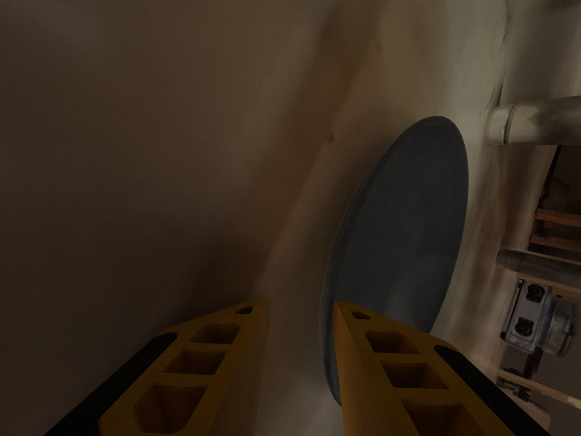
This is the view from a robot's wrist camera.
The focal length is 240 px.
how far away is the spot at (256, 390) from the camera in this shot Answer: 0.074 m
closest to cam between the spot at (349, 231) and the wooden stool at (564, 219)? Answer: the spot at (349, 231)
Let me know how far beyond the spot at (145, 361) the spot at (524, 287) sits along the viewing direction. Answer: 1.287 m
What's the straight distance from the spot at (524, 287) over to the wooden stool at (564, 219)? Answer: 0.491 m
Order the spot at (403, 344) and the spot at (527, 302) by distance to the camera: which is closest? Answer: the spot at (403, 344)
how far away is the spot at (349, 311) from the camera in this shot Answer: 0.079 m
